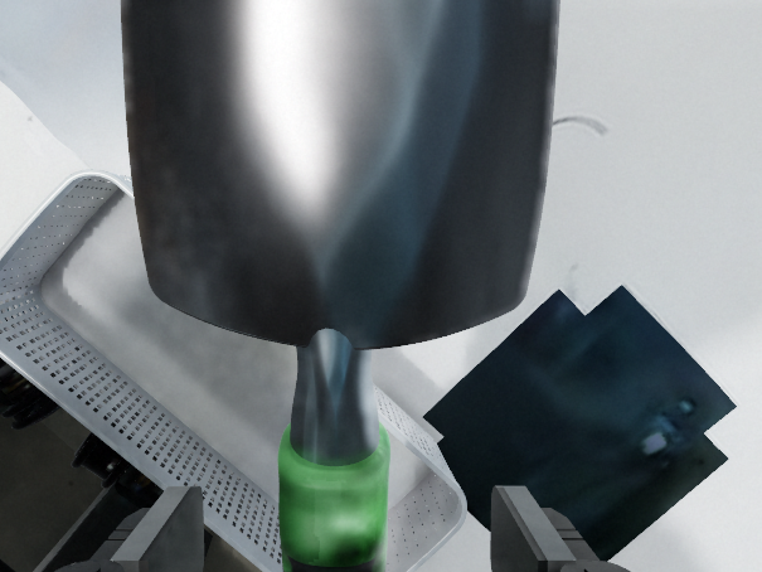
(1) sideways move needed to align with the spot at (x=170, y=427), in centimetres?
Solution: The left/right displacement of the spot at (x=170, y=427) relative to the tool tip is 9.9 centimetres left.
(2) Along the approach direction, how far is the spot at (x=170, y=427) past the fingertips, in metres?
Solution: Along where the gripper points, the separation between its tips and the spot at (x=170, y=427) is 0.198 metres.
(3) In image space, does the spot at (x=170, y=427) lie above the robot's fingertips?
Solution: Yes.
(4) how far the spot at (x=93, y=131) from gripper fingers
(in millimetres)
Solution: The spot at (x=93, y=131) sits 264 millimetres from the gripper's fingertips.
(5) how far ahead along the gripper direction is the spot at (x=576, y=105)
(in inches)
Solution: Depth-wise, along the approach, the spot at (x=576, y=105) lies in front of the fingers by 7.8 inches.
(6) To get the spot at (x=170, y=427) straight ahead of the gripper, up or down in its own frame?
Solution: In the end effector's frame, pointing straight at the spot at (x=170, y=427) requires the gripper to move down.
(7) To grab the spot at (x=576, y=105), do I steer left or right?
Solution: Compared with the jaws, the spot at (x=576, y=105) is off to the right.
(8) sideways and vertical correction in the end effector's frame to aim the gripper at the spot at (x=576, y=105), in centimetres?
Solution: To center the spot at (x=576, y=105) on the tool axis, the gripper moves 11.4 centimetres right and 13.4 centimetres up.
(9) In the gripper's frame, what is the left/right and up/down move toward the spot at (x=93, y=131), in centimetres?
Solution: Aligning the claw with the spot at (x=93, y=131) in the gripper's frame takes 13.3 centimetres left and 12.0 centimetres up.
